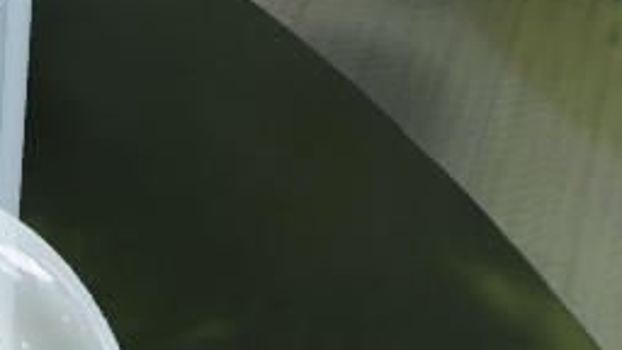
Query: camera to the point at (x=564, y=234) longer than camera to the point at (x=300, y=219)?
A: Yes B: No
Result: A
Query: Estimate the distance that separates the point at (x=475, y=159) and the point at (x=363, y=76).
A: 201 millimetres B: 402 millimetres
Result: A
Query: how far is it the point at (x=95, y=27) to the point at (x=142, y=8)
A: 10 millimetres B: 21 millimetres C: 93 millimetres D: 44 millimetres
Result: B
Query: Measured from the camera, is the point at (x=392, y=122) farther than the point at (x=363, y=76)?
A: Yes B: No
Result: B
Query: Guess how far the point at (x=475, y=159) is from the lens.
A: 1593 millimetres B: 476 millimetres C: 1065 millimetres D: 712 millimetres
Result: A
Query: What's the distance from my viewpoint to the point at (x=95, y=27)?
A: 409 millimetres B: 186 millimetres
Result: A
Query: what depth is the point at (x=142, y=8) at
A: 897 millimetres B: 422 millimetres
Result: B
